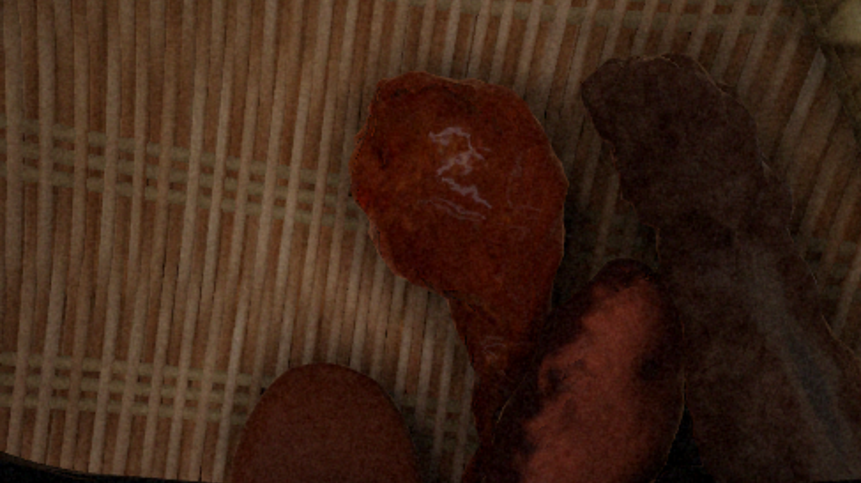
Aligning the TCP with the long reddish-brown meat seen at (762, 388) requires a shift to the right.
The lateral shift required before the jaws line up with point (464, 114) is 4 mm left.
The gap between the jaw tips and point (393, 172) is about 65 mm.
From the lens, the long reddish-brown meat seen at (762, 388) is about 138 mm away.
